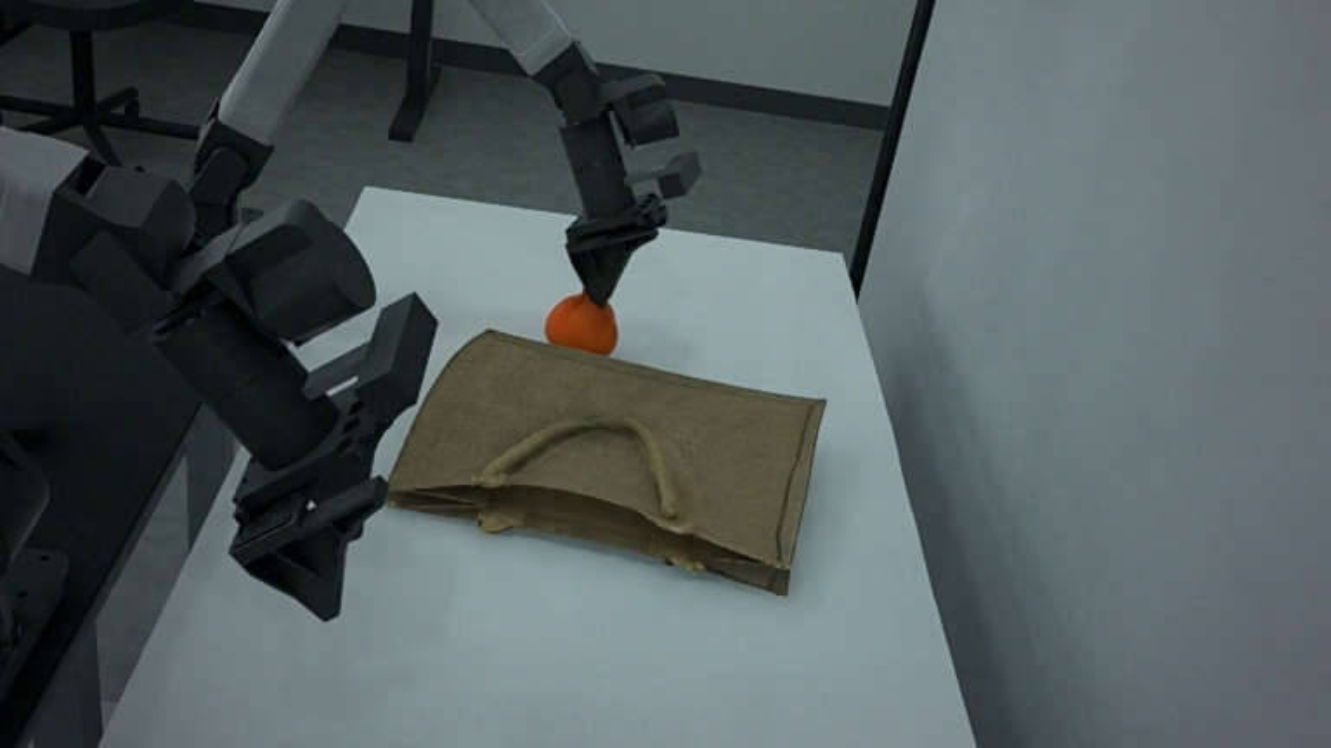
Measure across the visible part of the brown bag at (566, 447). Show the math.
Real size: about 38.4 cm
Edges: (416, 416), (805, 497)
Size in pixels = sqrt((805 - 416)^2 + (497 - 416)^2) = 397 px
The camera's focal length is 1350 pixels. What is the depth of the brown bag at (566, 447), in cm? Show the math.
Depth = focal length * real size / size in pixels = 1350 * 38.4 / 397 = 130.6 cm
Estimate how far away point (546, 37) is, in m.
1.338
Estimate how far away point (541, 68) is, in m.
1.351
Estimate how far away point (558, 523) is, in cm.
125.3
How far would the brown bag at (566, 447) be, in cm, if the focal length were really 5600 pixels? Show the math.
Depth = focal length * real size / size in pixels = 5600 * 38.4 / 397 = 541.7 cm
